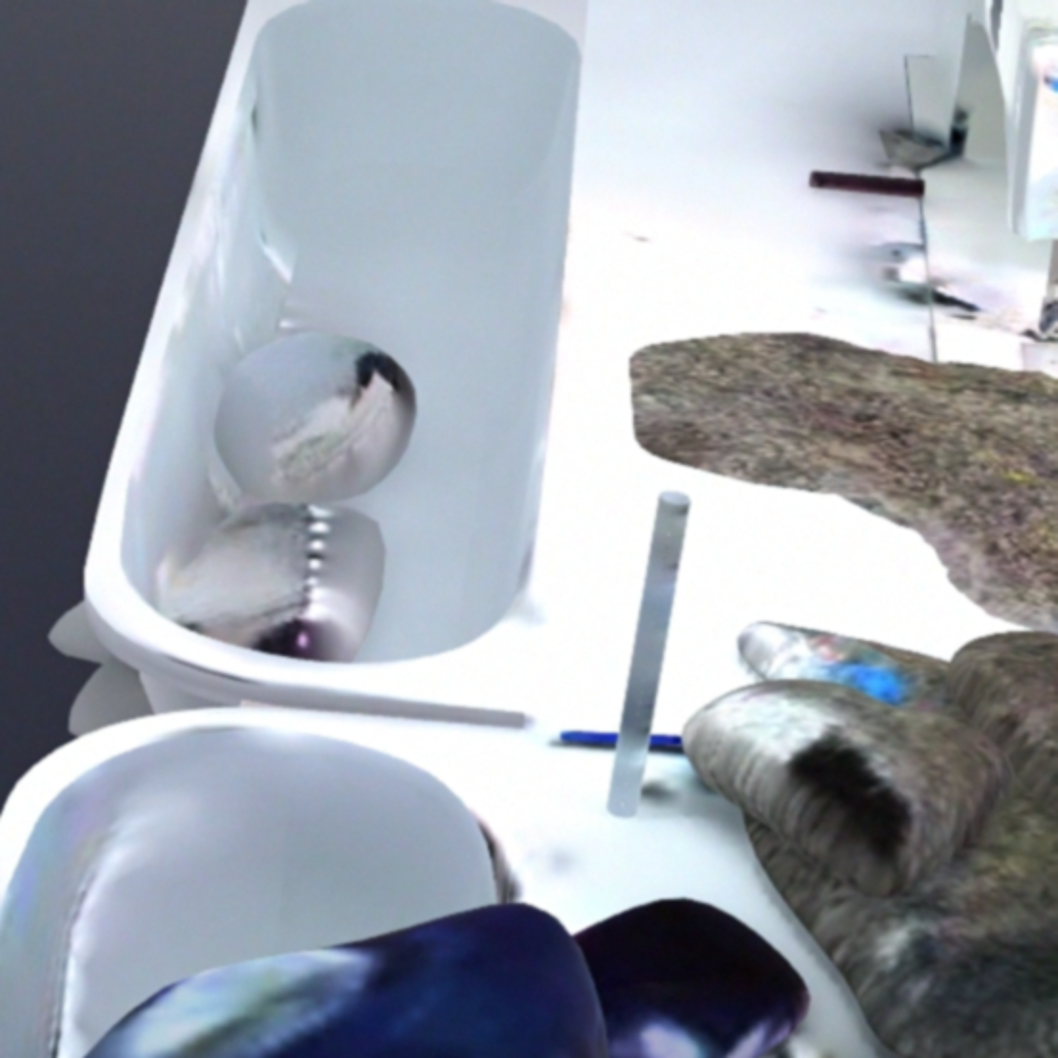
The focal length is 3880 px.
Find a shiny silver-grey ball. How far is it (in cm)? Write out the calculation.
Position in the image: (270, 440)
Edges: (216, 417), (414, 417)
Apparent span = 414 - 216 = 198 px
True span ≈ 14.8 cm
Distance = focal length · true span / apparent span = 3880 · 14.8 / 198 = 290.0 cm
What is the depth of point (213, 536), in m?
2.66
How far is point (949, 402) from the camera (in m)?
2.63
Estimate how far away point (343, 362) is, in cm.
277.2
